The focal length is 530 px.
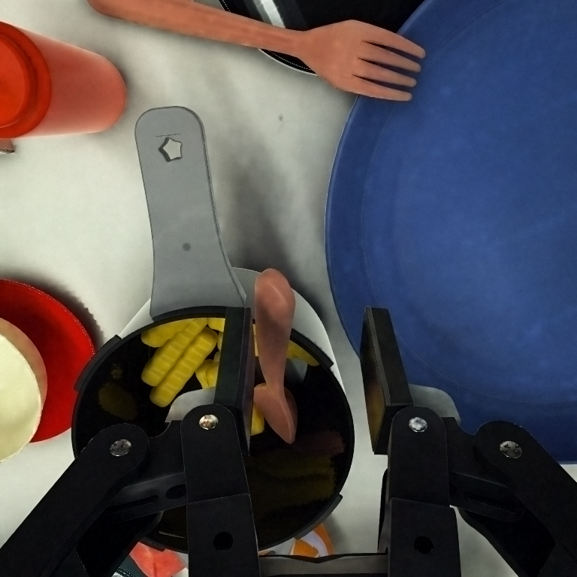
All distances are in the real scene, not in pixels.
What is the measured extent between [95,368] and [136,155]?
0.110 meters

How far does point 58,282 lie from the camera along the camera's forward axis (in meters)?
0.275

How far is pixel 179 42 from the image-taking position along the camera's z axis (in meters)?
0.241

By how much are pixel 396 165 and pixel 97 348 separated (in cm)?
18.4

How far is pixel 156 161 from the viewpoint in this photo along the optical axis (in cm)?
18.6

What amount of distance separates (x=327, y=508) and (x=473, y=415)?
105 mm

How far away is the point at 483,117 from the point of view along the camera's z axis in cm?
24.8

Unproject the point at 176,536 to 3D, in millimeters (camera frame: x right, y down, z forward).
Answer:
(-49, 110, 233)

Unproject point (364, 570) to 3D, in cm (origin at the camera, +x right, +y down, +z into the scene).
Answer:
(1.4, 5.1, 9.5)

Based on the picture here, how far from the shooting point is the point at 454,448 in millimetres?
118

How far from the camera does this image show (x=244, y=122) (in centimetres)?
25.2

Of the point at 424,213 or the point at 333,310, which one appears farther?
the point at 333,310

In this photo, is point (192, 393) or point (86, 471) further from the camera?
point (192, 393)

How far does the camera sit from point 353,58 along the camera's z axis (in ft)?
0.672

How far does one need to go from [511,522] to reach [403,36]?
17.6cm

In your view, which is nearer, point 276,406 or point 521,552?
point 521,552

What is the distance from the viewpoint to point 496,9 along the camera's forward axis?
0.752 ft
